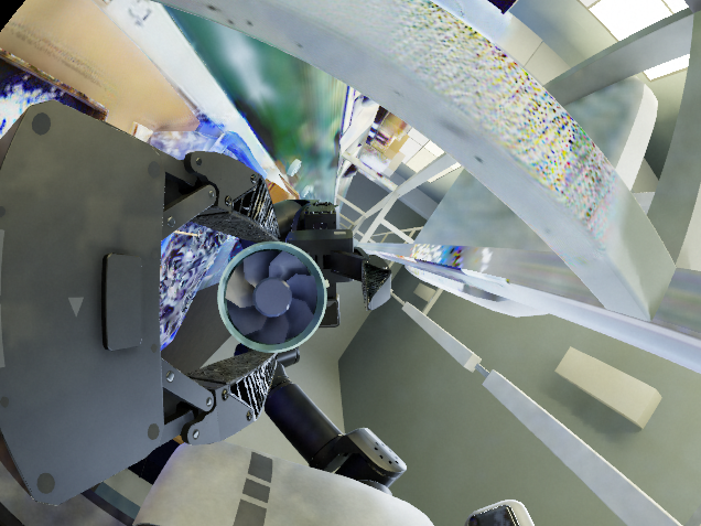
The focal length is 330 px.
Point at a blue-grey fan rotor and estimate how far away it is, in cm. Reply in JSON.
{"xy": [266, 286], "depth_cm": 18.2}
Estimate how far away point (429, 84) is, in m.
0.097
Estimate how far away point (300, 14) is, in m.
0.085
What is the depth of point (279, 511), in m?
0.236
